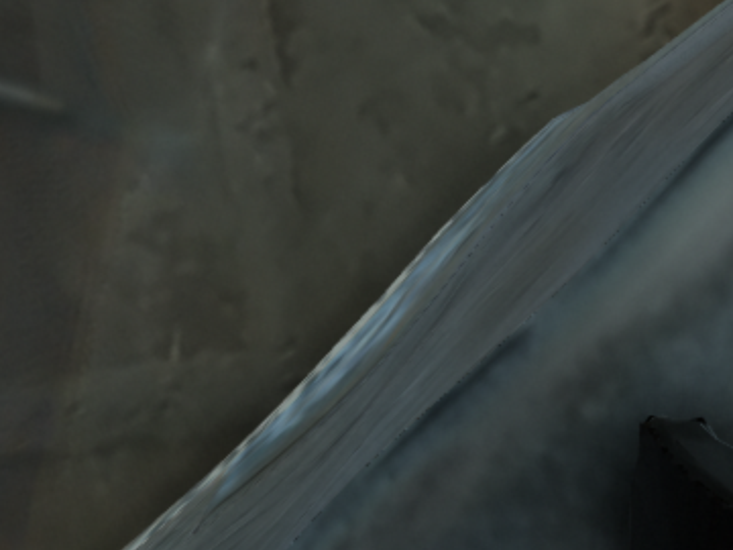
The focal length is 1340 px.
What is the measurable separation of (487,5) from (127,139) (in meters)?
0.099

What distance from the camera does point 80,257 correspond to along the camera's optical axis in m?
0.352

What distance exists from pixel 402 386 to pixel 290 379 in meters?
0.187

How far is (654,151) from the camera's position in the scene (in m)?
0.145

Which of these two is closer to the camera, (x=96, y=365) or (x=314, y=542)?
(x=314, y=542)

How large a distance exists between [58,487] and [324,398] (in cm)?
10.8

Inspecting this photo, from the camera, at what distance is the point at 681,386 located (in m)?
0.119

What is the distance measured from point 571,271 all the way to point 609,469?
0.018m

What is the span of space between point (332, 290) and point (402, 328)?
7.7 centimetres

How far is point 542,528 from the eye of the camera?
0.123 meters

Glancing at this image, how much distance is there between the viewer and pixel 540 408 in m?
0.122

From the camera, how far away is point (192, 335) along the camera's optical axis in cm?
34.7

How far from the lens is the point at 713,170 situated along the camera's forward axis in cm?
11.7

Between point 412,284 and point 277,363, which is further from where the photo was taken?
point 277,363

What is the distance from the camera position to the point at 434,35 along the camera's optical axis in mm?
336

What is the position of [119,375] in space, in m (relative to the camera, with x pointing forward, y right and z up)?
(0.350, -0.065, -0.027)

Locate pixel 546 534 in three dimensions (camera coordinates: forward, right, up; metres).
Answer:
(0.123, 0.016, -0.023)

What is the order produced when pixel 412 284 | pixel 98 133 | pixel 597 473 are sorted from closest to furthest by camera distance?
pixel 597 473 → pixel 412 284 → pixel 98 133

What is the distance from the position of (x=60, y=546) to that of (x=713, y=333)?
269 millimetres

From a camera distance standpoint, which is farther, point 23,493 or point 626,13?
point 23,493

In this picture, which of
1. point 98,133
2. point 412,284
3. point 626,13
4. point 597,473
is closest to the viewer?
point 597,473

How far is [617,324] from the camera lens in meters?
0.120

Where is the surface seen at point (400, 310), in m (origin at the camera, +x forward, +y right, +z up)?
(0.281, 0.007, -0.007)
